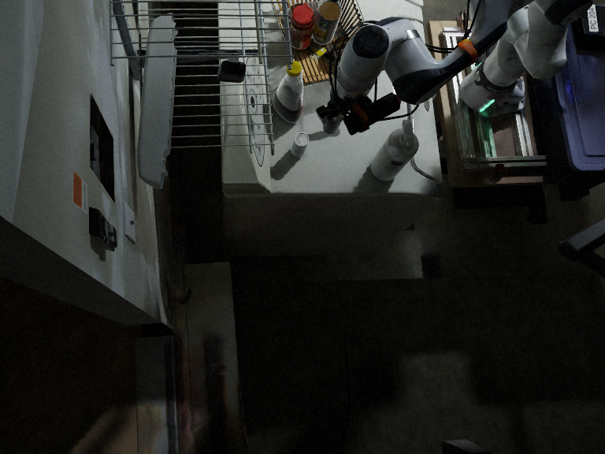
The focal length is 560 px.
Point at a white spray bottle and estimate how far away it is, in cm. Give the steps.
Position in the image: (389, 165)
Endpoints: (382, 145), (406, 164)
Apparent span = √((406 - 382)² + (164 - 145)²) = 31 px
Real span ≈ 8.4 cm
Depth = focal length × real span / apparent span = 560 × 8.4 / 31 = 151.7 cm
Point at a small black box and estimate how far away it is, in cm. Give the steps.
Position in the image: (236, 71)
Endpoints: (218, 70), (245, 70)
Apparent span = 245 - 218 = 27 px
Real span ≈ 4.8 cm
Depth = focal length × real span / apparent span = 560 × 4.8 / 27 = 99.6 cm
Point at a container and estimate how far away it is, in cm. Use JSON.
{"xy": [322, 31], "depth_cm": 165.3}
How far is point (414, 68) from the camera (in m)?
1.116
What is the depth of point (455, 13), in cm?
292.3
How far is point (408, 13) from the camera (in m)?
1.856
